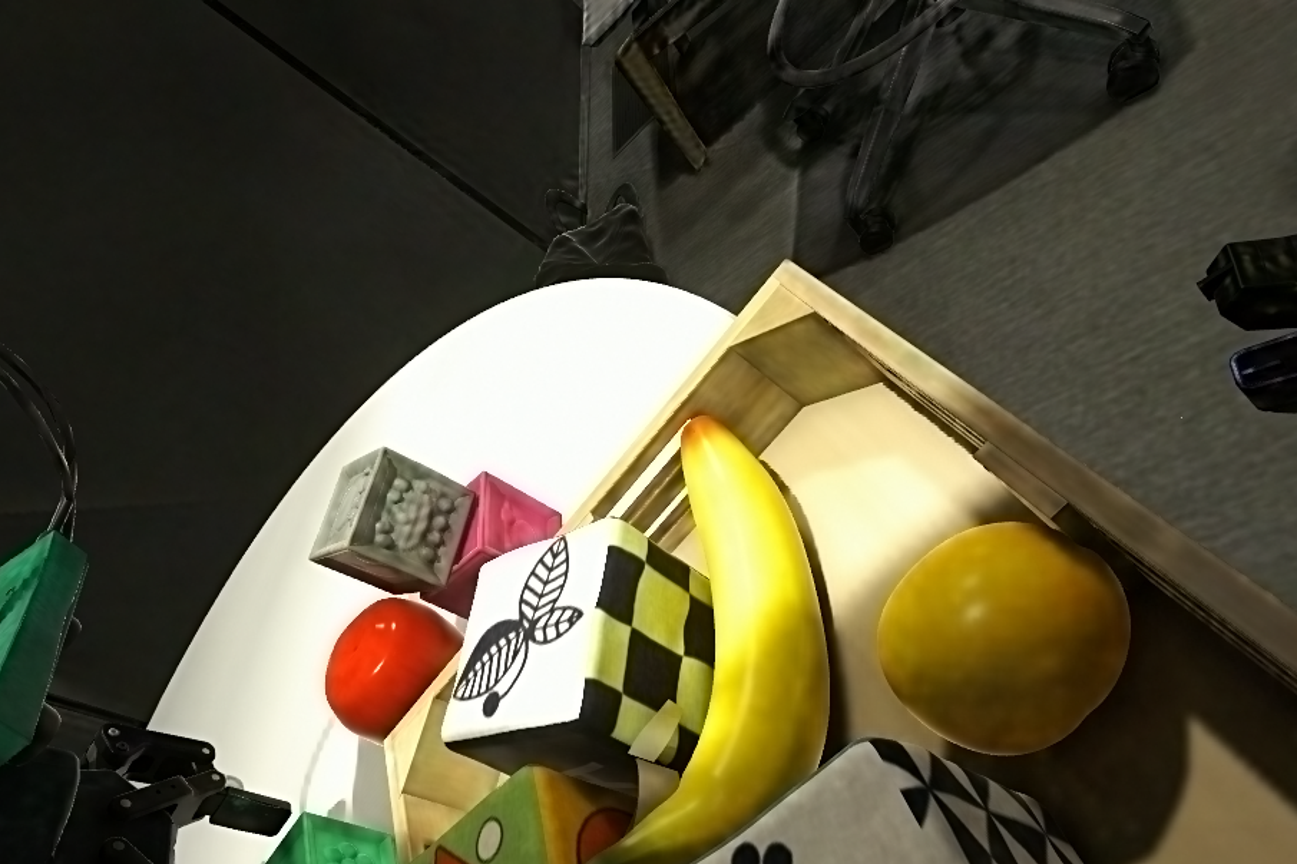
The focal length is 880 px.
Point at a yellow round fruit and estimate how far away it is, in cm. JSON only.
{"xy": [975, 612], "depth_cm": 20.9}
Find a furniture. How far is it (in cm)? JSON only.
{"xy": [659, 26], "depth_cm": 183.6}
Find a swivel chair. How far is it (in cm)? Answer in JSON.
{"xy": [883, 39], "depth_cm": 152.2}
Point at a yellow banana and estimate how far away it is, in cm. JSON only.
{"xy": [780, 611], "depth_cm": 29.1}
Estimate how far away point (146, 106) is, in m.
1.542
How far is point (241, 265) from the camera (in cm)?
152.8
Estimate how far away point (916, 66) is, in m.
1.429
